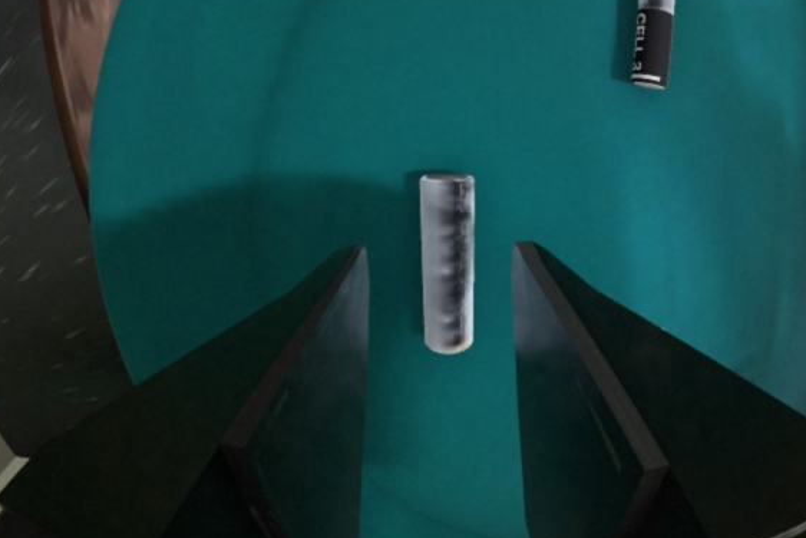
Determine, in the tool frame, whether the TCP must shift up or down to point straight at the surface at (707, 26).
Move up.
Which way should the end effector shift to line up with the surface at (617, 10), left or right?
Hmm, right.
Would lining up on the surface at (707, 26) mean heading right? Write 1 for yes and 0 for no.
1
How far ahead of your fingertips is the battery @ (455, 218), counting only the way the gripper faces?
1.3cm in the pointing direction.
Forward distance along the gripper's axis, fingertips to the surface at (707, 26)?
That'd be 3.0cm.
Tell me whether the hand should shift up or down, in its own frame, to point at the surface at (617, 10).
The gripper should go up.
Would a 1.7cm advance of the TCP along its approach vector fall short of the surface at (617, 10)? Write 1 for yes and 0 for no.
1
